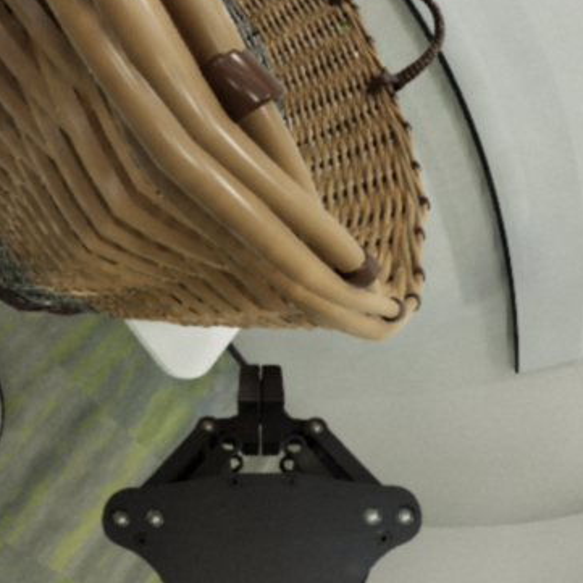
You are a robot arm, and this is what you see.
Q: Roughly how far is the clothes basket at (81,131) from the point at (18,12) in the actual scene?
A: 0.021m.
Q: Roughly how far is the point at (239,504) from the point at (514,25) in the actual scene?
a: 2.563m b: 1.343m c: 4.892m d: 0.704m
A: d
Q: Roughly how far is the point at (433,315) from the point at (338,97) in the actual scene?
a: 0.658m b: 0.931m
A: a
